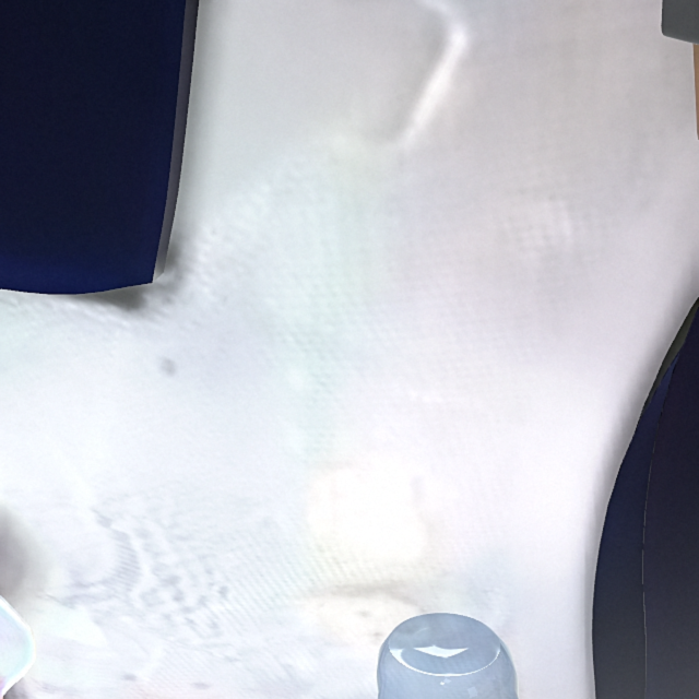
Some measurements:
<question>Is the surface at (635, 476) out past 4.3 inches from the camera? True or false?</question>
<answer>true</answer>
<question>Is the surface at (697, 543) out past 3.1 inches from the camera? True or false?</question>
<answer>true</answer>
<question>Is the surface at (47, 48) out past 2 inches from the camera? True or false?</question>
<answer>true</answer>
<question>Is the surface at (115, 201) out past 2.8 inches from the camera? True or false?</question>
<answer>true</answer>
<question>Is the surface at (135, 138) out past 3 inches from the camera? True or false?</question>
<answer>true</answer>
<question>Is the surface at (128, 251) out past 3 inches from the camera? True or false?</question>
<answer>true</answer>
